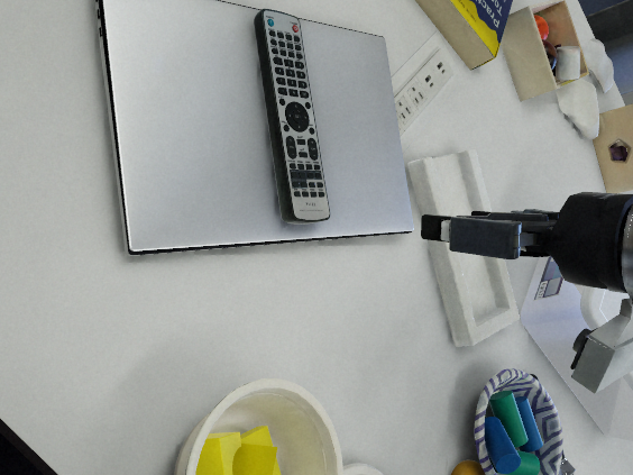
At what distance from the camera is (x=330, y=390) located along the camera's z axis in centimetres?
69.2

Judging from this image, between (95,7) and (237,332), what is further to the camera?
(237,332)

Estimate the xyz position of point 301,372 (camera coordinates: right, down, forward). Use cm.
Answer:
(-1.4, 12.6, 67.2)

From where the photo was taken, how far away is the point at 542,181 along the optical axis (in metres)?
1.045

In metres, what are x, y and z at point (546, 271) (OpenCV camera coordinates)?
(0.315, 0.046, 0.962)

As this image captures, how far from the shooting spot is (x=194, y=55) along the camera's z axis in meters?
0.619

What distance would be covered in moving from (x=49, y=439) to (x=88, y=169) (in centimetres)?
20.2

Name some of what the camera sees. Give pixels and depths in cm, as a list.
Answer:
- silver laptop (203, 192): 60.4 cm

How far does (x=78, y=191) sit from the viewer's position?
0.552 m

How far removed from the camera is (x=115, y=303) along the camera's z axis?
55.8 centimetres

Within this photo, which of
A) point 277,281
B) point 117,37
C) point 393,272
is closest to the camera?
point 117,37

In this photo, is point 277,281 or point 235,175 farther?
point 277,281

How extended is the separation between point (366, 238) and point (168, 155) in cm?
25.8

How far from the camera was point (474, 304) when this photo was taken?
0.856m

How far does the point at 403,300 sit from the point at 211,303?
253 millimetres

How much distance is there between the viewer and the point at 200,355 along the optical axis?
60.1 cm

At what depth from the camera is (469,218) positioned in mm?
550

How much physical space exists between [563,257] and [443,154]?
0.379m
